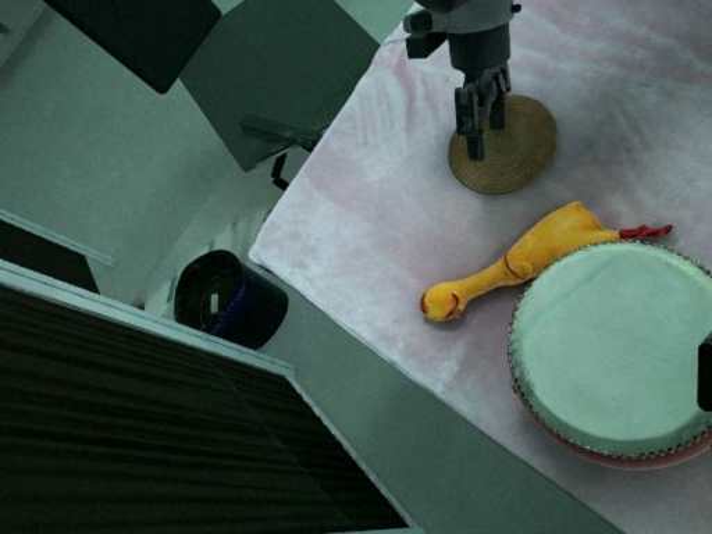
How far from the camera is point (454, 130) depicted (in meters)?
0.901

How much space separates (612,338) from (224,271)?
131.6cm

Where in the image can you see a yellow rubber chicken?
[448,306]

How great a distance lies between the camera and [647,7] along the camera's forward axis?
2.715 ft

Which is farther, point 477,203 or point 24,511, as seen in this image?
point 477,203

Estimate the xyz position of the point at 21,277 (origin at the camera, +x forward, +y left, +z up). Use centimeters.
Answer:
(101.5, 55.9, -1.7)

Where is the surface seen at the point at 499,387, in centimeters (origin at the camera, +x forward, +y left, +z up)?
(74.6, -17.7, -14.8)

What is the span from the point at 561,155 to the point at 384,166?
0.261 m

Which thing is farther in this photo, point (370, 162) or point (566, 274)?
point (370, 162)

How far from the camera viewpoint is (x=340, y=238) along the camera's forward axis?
0.927 meters

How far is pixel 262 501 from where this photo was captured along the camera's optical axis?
1.003 metres

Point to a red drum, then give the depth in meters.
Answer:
(620, 353), 0.579 meters

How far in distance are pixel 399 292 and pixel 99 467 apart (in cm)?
45.1

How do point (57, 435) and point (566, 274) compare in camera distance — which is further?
point (57, 435)

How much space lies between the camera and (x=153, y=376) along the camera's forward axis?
3.616 feet

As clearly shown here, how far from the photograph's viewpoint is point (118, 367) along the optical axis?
1032 millimetres

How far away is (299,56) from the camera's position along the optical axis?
1.543m

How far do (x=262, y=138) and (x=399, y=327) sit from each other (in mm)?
836

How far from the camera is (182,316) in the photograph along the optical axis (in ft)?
5.494
